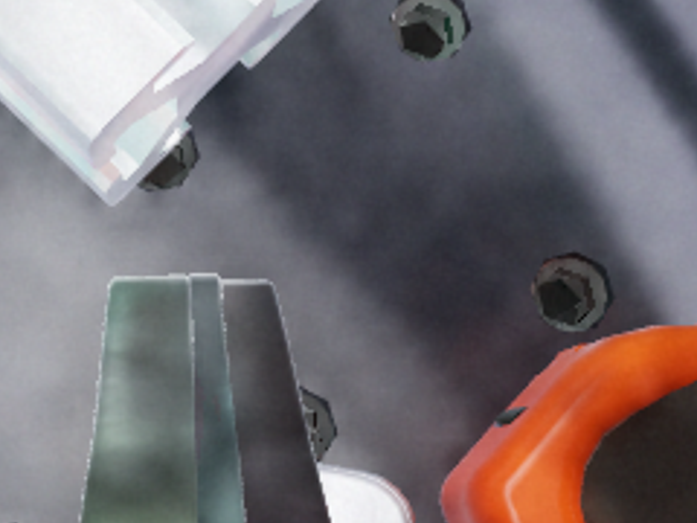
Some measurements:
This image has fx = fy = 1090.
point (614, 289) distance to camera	95 millimetres
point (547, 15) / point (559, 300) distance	24 millimetres
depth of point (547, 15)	98 millimetres
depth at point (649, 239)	96 millimetres
